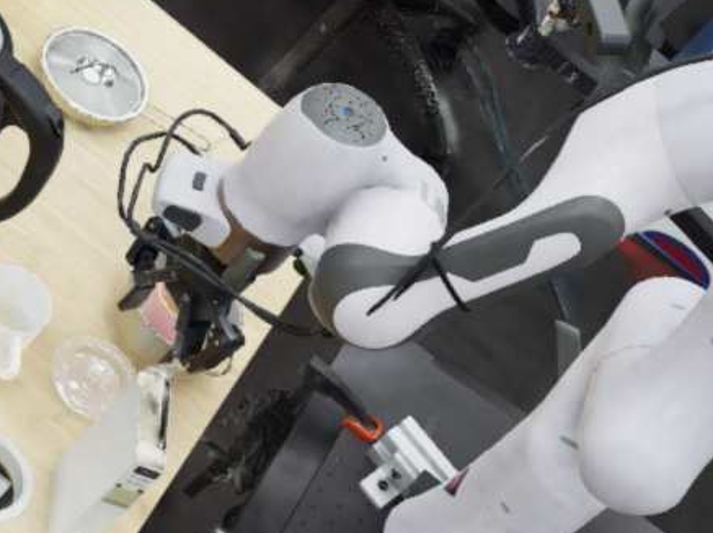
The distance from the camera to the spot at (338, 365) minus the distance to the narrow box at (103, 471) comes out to 0.48 m.
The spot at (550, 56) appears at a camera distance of 2.23 m.
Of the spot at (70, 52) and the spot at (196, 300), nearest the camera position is the spot at (196, 300).
